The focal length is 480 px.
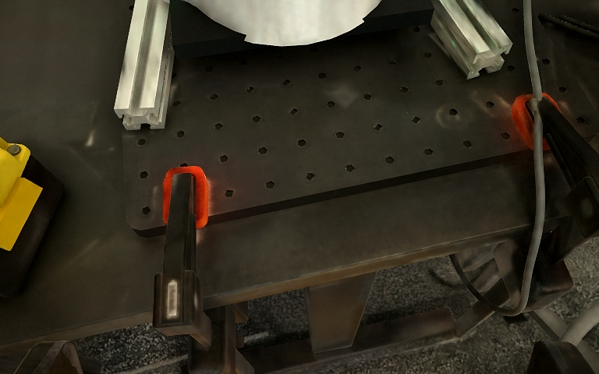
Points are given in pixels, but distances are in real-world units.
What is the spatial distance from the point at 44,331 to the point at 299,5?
239mm

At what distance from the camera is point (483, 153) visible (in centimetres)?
30.1

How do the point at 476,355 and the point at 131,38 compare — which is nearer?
the point at 131,38

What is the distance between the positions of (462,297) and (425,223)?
0.896 m

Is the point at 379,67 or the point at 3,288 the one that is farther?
the point at 379,67

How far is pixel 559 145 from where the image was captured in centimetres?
27.9

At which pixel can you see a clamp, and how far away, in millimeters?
(175, 315), 229 millimeters

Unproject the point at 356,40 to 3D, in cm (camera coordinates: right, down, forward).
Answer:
(4.1, -10.6, 34.9)

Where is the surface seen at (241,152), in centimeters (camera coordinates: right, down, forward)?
(-3.7, -2.2, 30.8)

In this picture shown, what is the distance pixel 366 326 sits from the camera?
41.71 inches

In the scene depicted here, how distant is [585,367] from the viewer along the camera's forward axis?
0.267 ft

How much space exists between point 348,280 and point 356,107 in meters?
0.263

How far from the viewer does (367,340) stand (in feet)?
3.430

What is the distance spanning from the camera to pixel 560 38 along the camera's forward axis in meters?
0.358

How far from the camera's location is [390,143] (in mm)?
307

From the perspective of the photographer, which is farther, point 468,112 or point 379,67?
point 379,67

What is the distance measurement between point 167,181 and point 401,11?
0.184 meters

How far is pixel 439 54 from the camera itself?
339mm
